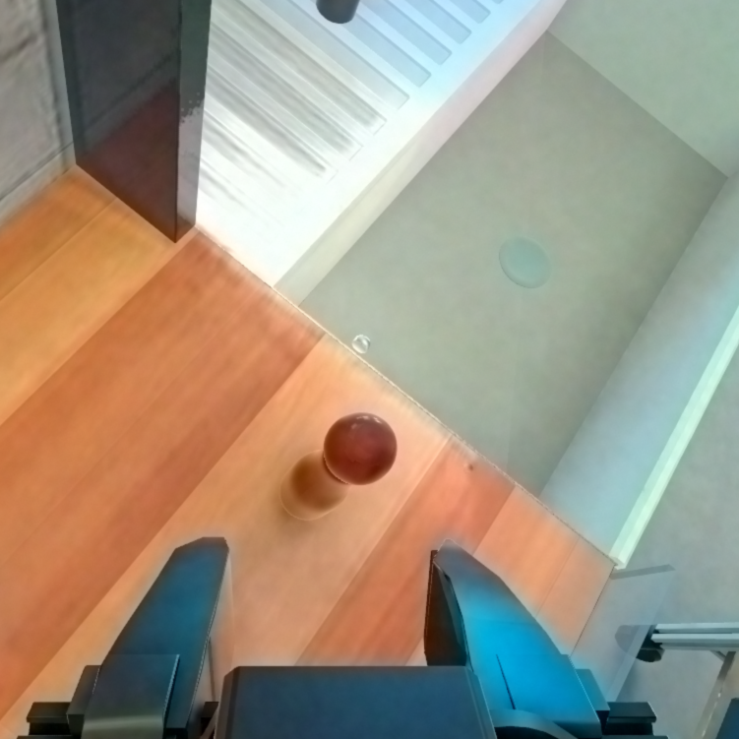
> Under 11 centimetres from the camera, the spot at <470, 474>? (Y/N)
N
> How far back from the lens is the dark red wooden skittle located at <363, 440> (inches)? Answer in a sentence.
In camera coordinates, the dark red wooden skittle located at <363, 440> has a depth of 6.5 inches.
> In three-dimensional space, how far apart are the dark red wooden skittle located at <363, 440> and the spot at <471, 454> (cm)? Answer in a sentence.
The actual distance between the dark red wooden skittle located at <363, 440> and the spot at <471, 454> is close to 10.0 centimetres.
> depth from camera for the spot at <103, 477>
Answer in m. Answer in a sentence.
The distance between the lens and the spot at <103, 477> is 0.211 metres.
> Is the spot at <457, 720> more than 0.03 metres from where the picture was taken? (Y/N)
Y
